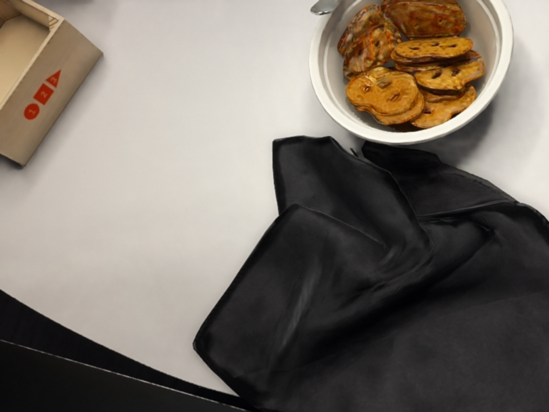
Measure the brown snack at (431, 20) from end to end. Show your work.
Actual size ~ 6.3 cm
Edge pixels: (386, 20), (466, 20)
Apparent size = 466 - 386 = 80 px
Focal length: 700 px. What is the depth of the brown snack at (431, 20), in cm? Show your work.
Depth = focal length * actual size / apparent size = 700 * 6.3 / 80 = 55.1 cm
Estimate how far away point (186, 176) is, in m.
0.611
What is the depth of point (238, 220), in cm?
58.6
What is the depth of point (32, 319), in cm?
147.5
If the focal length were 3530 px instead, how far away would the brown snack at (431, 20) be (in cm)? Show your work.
Depth = focal length * actual size / apparent size = 3530 * 6.3 / 80 = 278.0 cm
